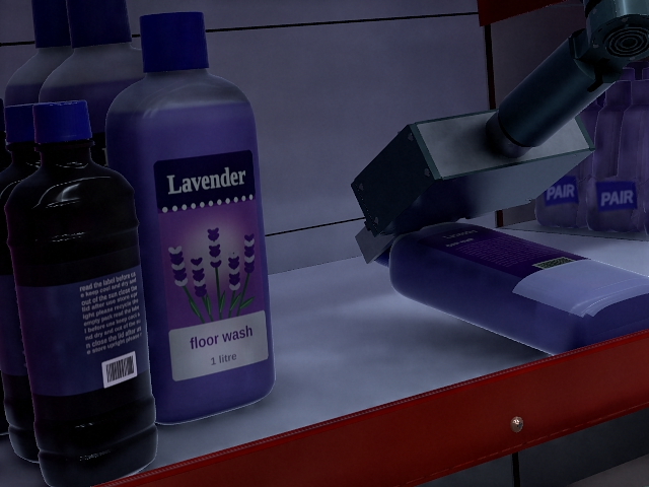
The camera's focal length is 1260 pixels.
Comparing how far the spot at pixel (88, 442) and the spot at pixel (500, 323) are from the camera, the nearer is the spot at pixel (88, 442).
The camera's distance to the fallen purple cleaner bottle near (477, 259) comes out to 860mm.
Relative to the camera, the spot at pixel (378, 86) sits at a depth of 1298mm.
